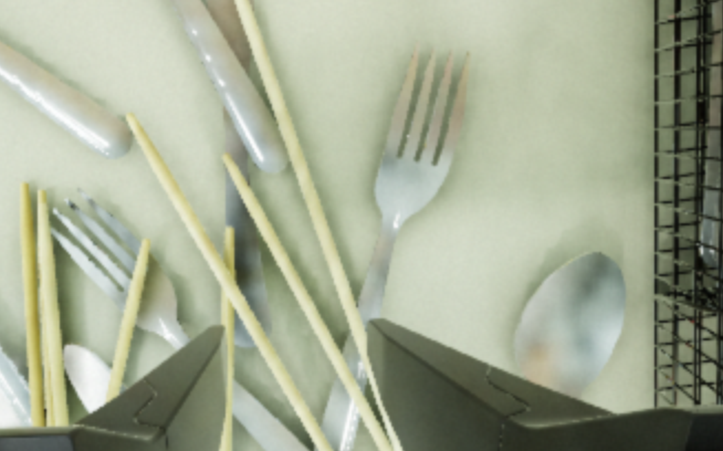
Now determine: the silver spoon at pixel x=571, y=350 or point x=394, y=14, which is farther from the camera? The silver spoon at pixel x=571, y=350.
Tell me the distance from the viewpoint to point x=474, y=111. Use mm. Around 185 mm.
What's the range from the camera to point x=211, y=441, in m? Roughly 0.076 m from the viewpoint.
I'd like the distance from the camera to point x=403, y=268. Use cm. It's about 18.2 cm away.
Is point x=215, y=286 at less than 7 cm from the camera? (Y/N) N
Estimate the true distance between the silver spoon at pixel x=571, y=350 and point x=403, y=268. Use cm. The distance is about 7.7 cm.
